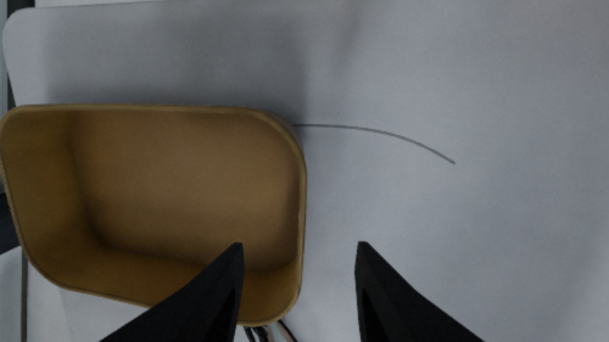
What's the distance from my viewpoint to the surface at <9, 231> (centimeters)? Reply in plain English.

The depth of the surface at <9, 231> is 63.1 centimeters.

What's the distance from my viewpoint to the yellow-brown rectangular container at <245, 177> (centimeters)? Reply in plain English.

The depth of the yellow-brown rectangular container at <245, 177> is 18.5 centimeters.

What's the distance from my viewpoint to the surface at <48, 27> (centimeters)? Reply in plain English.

The depth of the surface at <48, 27> is 18.7 centimeters.

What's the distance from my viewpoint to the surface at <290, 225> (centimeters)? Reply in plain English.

The depth of the surface at <290, 225> is 18.8 centimeters.

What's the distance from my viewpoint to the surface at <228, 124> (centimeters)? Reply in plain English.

The depth of the surface at <228, 124> is 17.7 centimeters.

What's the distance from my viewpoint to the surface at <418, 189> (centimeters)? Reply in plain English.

The depth of the surface at <418, 189> is 17.5 centimeters.

